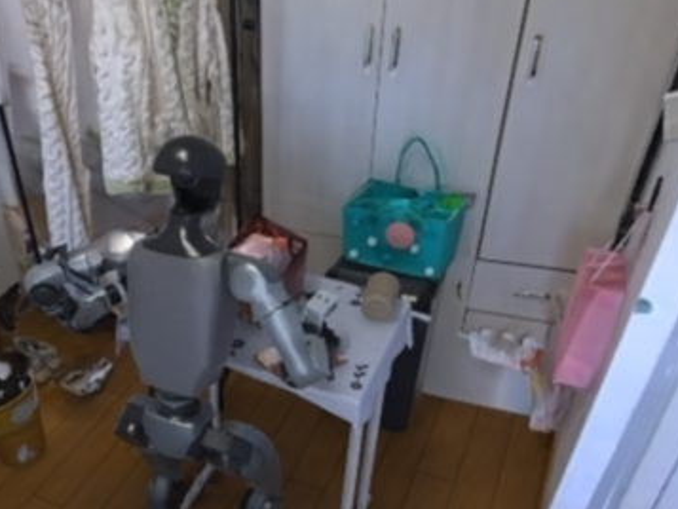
The teal handbag near (422,232) or the pink bag near (585,314), which one's closer?

That would be the pink bag.

I'd like the distance from the camera to the bin near (4,420). A rough figure will do.

Close to 2.0 m.

Could you tell me how far apart the pink bag near (585,314) and the surface at (198,405) really are? A rough figure will do.

They're about 1.0 m apart.

Tell me how much more distant the surface at (583,198) is than the surface at (198,405). A rough figure will do.

It's 0.8 m farther away.

Where along the depth axis is the surface at (143,477), counting from the camera? A rough figure will do.

Roughly 2.1 m.

If you stretched a string from the teal handbag near (422,232) straight to the surface at (583,198), how long would it be? A rough figure will do.

0.4 m or so.

Distance of the surface at (574,242) from the lens? A rough figure will do.

Around 2.2 m.

Estimate depth: the surface at (403,230). A rough figure will do.

The camera is 2.0 m from the surface at (403,230).

